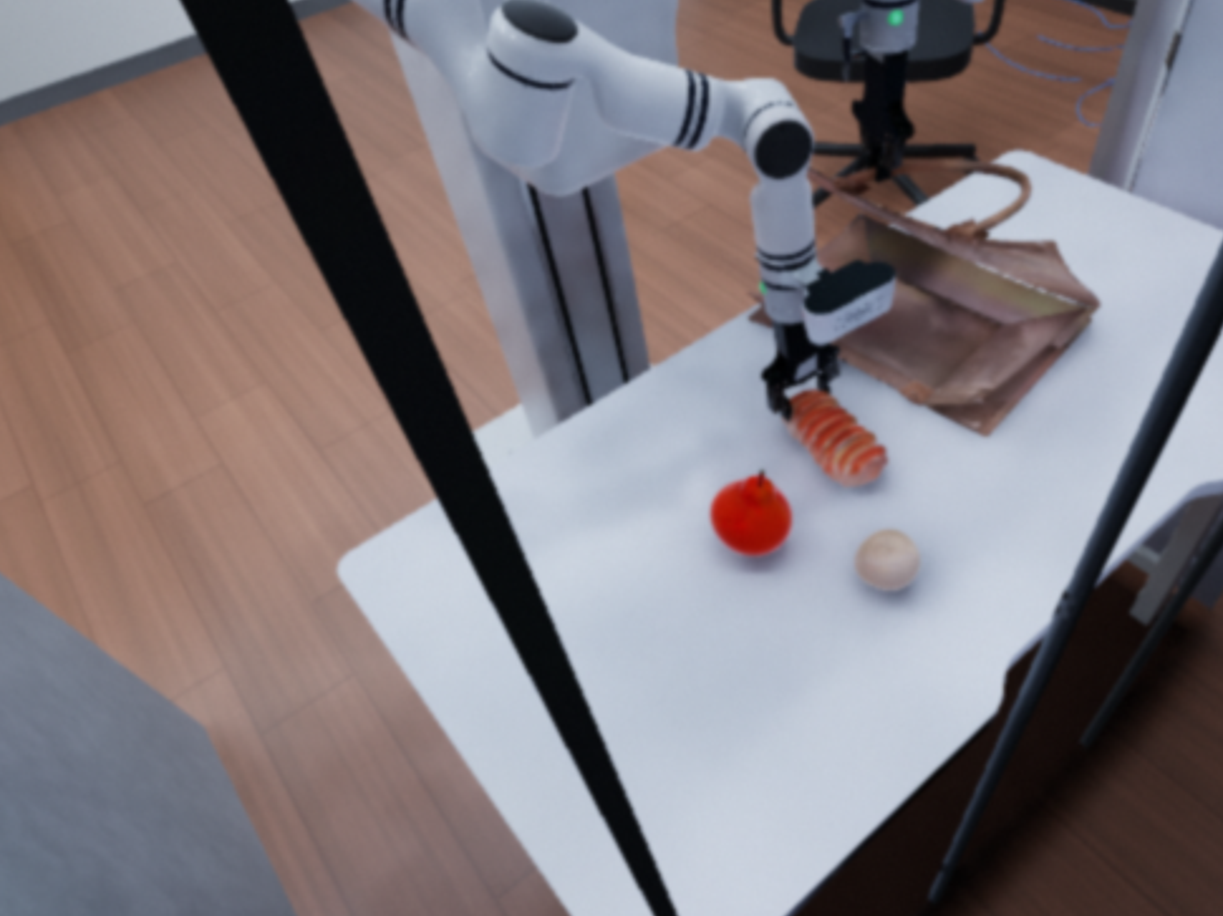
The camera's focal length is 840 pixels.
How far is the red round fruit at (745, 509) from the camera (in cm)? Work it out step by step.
Real size ≈ 8.2 cm
Endpoints: (725, 487), (778, 547)
Size in pixels = sqrt((778 - 725)^2 + (547 - 487)^2) = 80 px
Distance = focal length * real size / size in pixels = 840 * 8.2 / 80 = 86.1 cm
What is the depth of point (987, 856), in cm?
139.6
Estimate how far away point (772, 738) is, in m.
0.772
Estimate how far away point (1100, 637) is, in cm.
162.5
